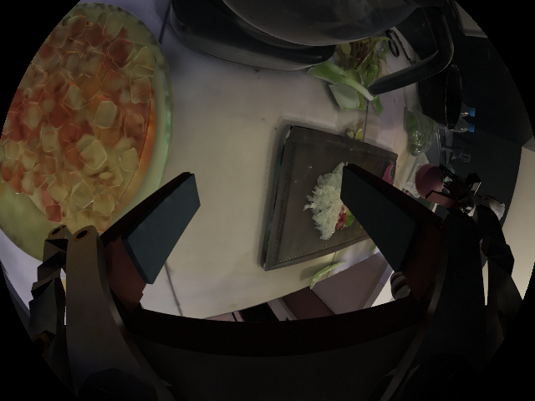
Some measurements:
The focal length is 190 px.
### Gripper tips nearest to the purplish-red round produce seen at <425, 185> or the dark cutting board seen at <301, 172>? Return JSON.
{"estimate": "dark cutting board"}

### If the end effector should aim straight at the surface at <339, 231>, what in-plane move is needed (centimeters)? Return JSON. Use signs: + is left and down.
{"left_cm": -13.3, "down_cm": 15.5}

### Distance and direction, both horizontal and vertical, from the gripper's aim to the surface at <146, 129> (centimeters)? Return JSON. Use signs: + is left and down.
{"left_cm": 10.4, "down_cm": -3.5}

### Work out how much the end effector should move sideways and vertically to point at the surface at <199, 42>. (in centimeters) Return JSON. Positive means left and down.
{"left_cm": 6.1, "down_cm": -11.2}

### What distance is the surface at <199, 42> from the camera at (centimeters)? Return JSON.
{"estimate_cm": 11.9}

